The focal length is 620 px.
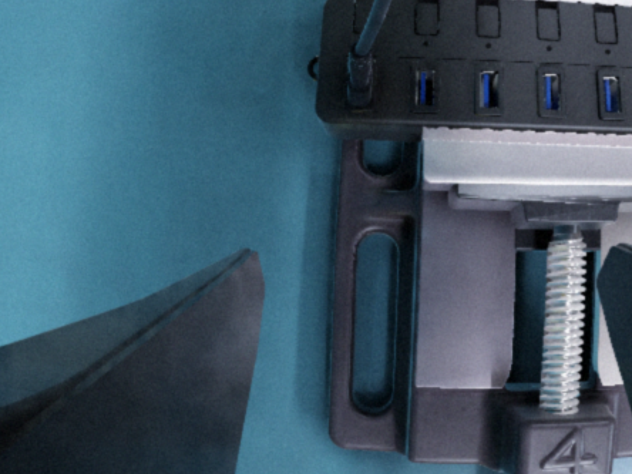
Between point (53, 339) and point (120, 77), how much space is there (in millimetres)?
237

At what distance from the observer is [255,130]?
0.257 m

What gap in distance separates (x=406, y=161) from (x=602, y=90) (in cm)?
8.3

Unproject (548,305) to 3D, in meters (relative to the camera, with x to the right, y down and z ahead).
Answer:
(0.078, 0.025, 0.199)

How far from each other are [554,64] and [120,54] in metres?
0.191

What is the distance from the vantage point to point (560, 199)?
0.188m

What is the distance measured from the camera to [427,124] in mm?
192

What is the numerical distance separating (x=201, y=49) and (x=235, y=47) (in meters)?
0.016

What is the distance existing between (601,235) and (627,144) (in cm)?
3.8

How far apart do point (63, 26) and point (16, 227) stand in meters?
0.099

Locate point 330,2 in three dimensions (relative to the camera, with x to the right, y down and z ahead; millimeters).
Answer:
(4, -79, 199)

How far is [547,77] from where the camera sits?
18.6 centimetres

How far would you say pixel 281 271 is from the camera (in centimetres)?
25.3

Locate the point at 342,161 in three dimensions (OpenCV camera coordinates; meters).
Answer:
(0.010, -0.030, 0.241)

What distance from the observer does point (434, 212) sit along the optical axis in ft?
0.704

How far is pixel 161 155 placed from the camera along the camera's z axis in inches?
10.34

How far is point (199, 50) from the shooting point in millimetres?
263

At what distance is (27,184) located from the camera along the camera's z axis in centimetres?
27.1
